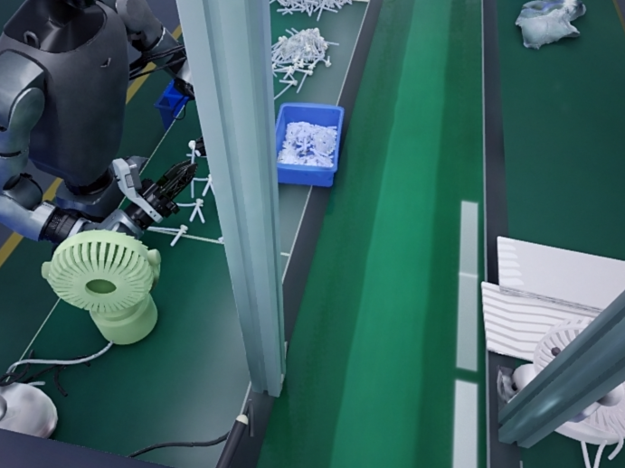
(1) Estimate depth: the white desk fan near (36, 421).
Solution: 624 millimetres
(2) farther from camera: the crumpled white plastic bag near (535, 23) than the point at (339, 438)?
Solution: yes
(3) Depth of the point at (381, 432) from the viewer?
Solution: 661 millimetres
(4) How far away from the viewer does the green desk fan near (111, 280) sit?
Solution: 622 millimetres
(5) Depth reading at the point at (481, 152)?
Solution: 1029 millimetres
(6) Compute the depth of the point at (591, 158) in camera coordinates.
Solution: 1036 millimetres
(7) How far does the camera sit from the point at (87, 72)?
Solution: 695 millimetres
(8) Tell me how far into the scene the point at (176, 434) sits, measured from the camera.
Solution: 648 millimetres
